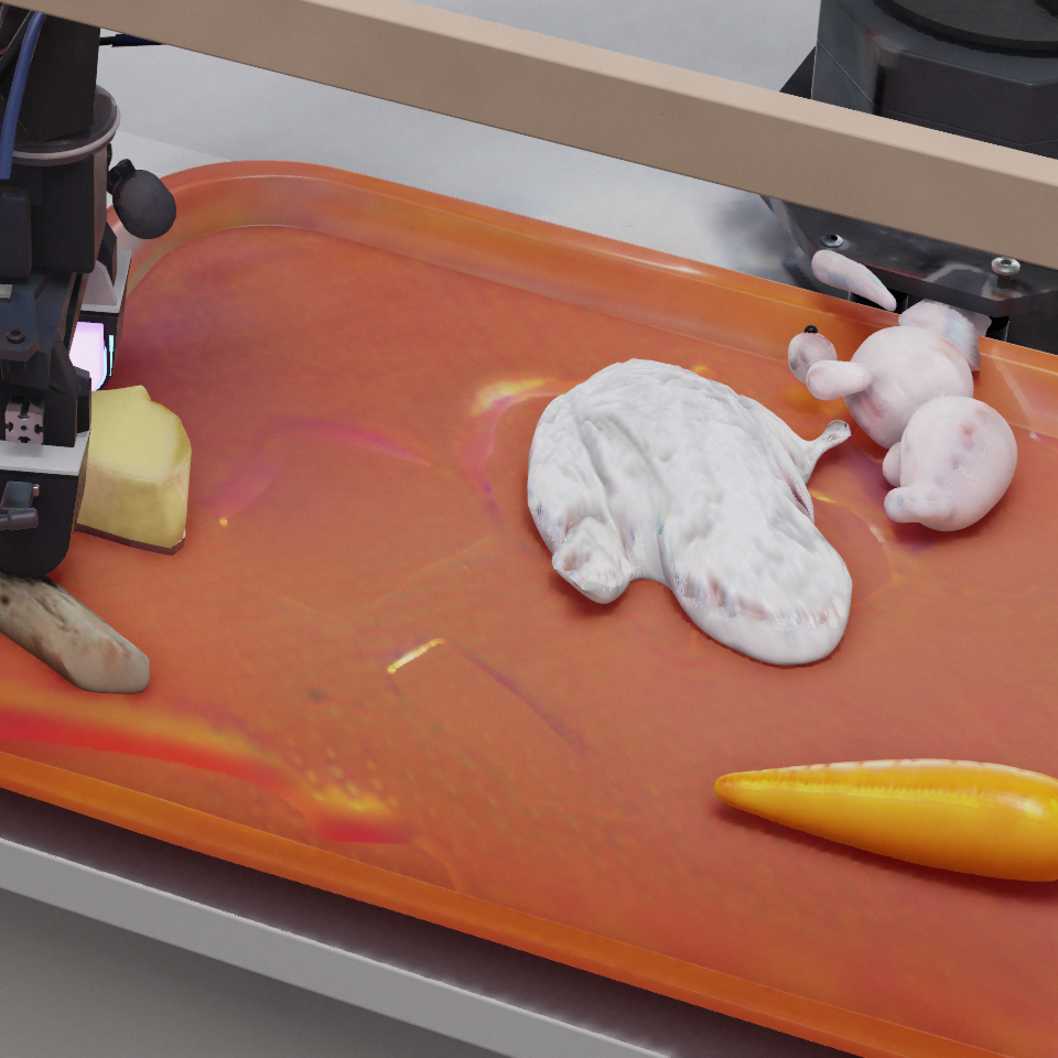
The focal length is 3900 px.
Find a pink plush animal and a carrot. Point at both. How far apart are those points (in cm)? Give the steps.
Pink plush animal: pixel (969, 476), depth ≈ 109.3 cm
Carrot: pixel (1010, 809), depth ≈ 97.4 cm
Difference in the image plane ≈ 8.5 cm
Depth difference = 109.3 − 97.4 = 11.9 cm
Distance = √(difference in the image plane² + depth difference²) = √(8.5² + 11.9²) = 14.6 cm
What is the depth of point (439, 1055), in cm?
101.3
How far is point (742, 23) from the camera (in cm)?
135.4
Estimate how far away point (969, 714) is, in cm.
104.4
